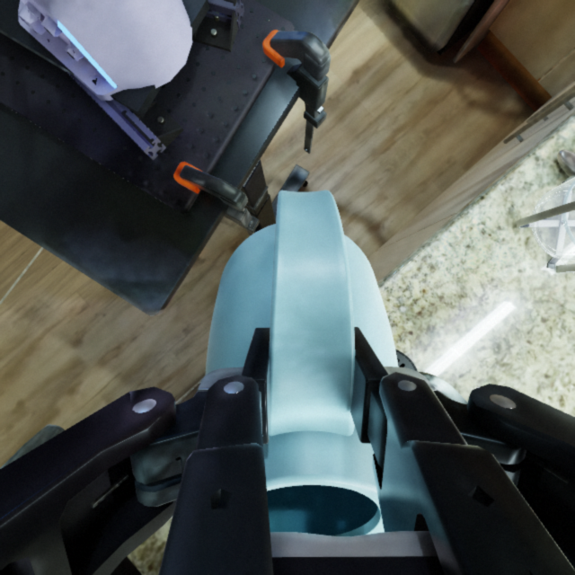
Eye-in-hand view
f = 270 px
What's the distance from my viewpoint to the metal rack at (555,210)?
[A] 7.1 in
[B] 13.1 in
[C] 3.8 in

[B] 13.1 in

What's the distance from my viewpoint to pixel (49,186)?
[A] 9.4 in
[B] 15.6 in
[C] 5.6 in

[B] 15.6 in

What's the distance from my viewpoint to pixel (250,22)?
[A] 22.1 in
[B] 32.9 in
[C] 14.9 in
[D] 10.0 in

[C] 14.9 in

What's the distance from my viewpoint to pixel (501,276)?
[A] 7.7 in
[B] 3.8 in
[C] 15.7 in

[C] 15.7 in

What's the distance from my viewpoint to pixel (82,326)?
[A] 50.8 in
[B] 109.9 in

[A] 50.8 in

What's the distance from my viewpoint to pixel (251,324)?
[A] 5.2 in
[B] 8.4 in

[A] 5.2 in

